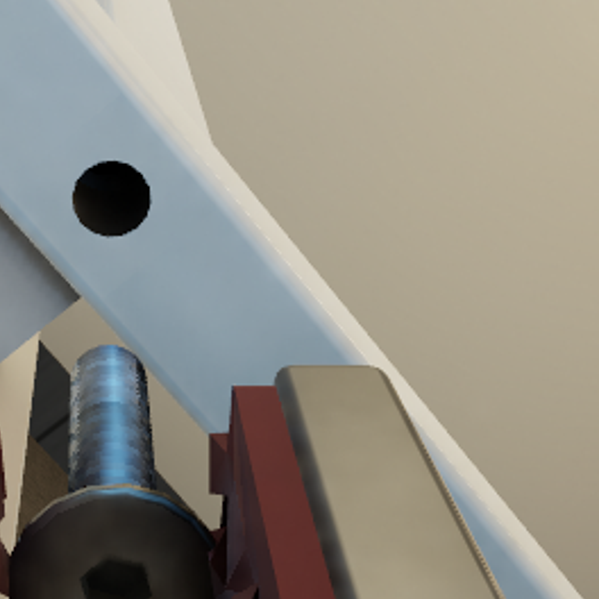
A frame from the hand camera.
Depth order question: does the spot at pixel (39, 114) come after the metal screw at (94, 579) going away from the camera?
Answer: Yes
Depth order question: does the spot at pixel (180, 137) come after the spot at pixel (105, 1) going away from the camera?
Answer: No
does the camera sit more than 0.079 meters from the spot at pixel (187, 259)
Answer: Yes
